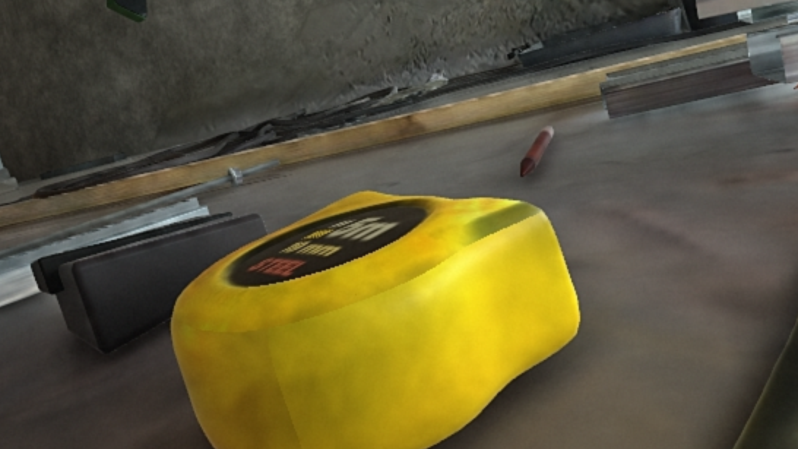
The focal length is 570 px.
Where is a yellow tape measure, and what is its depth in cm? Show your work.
Location: (485, 299)
Edge pixels: (196, 414), (557, 240)
Size in pixels = √((557 − 196)² + (414 − 240)²) = 401 px
Actual size ≈ 7.1 cm
Distance from the camera = focal length × actual size ÷ size in pixels = 570 × 7.1 ÷ 401 = 10.1 cm
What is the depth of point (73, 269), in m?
0.172
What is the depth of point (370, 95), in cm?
101.9
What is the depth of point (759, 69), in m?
0.256
